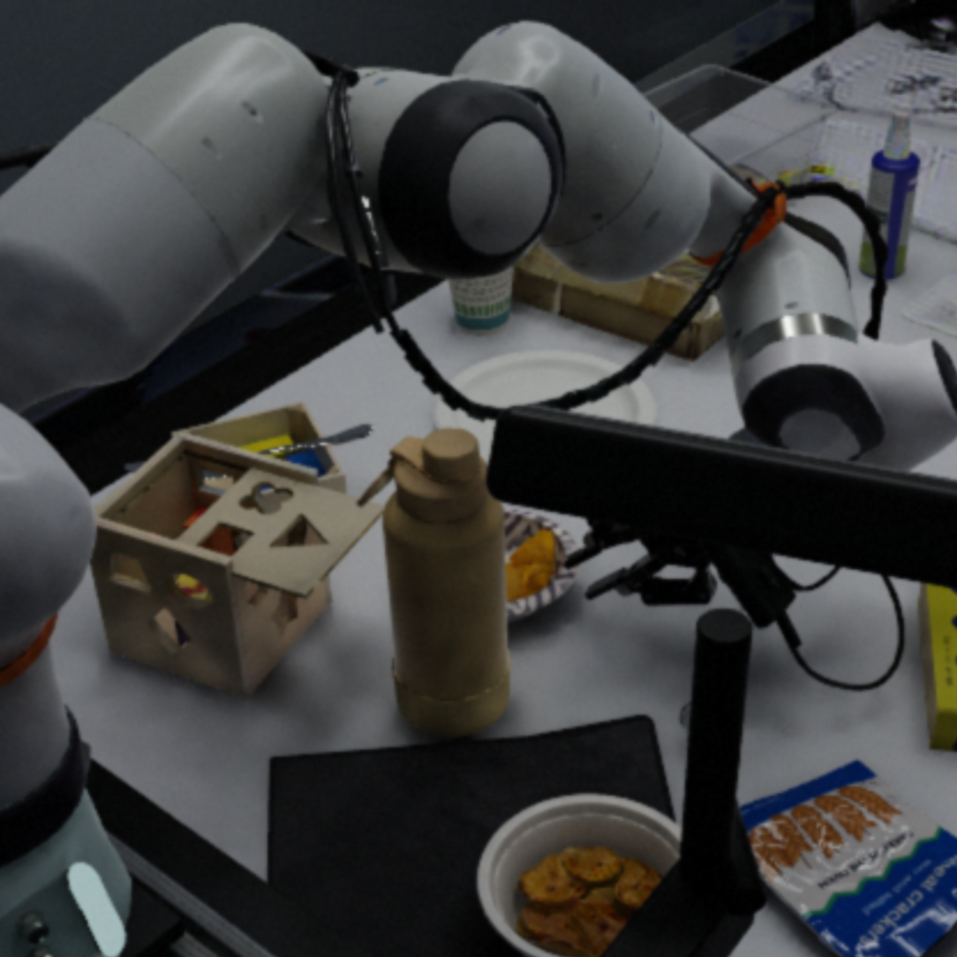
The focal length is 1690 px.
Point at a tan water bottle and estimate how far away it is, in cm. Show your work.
Pixel: (430, 614)
Edge pixels: (389, 615), (506, 611)
Span in pixels = √((506 − 389)² + (615 − 611)²) = 117 px
Physical span ≈ 9.0 cm
Distance = focal length × physical span ÷ span in pixels = 1690 × 9.0 ÷ 117 = 130.0 cm
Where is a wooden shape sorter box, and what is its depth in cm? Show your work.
Pixel: (261, 577)
Edge pixels: (182, 675), (258, 454)
Span in pixels = √((258 − 182)² + (675 − 454)²) = 234 px
Physical span ≈ 19.4 cm
Distance = focal length × physical span ÷ span in pixels = 1690 × 19.4 ÷ 234 = 140.1 cm
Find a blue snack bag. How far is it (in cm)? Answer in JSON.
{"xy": [902, 879], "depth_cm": 117.8}
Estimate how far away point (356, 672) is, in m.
1.412
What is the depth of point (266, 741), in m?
1.351
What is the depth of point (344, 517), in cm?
136.4
